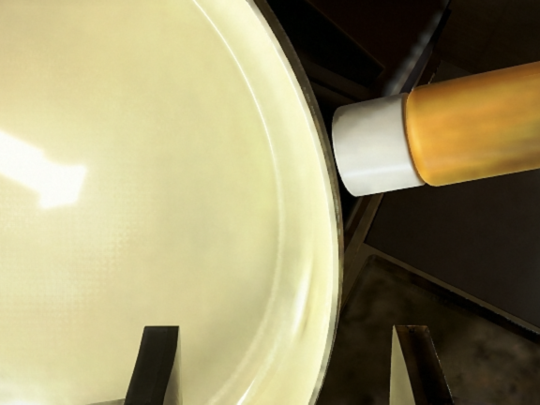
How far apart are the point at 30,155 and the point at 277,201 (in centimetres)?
9.6

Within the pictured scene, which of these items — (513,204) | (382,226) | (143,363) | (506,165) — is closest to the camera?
(143,363)

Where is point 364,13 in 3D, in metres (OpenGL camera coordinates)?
(0.058, 0.117, -0.530)

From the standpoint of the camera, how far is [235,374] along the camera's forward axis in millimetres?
333

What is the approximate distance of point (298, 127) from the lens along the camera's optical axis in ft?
0.953

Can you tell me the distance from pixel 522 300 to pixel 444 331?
0.121 m

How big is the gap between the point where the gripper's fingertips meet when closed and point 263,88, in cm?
13.0

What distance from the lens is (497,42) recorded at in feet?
3.785

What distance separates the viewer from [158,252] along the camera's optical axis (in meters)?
0.325

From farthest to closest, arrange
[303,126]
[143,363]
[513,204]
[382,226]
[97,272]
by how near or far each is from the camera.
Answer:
[513,204] → [382,226] → [97,272] → [303,126] → [143,363]

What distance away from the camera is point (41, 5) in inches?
12.05

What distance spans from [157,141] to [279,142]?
45 millimetres

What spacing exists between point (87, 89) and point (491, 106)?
150 millimetres

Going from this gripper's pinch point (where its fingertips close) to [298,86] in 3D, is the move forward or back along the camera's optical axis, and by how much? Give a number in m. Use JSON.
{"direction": "forward", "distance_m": 0.056}

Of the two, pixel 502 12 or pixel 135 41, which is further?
pixel 502 12

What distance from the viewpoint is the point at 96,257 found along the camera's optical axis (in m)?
0.331

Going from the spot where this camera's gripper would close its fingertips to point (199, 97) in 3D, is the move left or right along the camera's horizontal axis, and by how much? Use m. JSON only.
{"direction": "left", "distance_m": 0.029}

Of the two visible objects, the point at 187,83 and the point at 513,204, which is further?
the point at 513,204

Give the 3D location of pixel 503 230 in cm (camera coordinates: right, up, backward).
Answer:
(16.0, -1.9, -58.7)

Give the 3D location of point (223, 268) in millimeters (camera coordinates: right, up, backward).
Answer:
(-17, -25, -321)

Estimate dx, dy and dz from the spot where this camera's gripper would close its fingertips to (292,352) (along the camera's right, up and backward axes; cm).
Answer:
(0.5, -2.0, -12.4)

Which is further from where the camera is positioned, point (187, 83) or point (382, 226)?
point (382, 226)

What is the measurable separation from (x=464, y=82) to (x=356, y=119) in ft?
0.106

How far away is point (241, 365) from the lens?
1.087 ft

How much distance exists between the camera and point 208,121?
306 millimetres

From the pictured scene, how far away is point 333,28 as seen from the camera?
1.206 feet

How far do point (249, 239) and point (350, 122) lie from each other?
0.081m
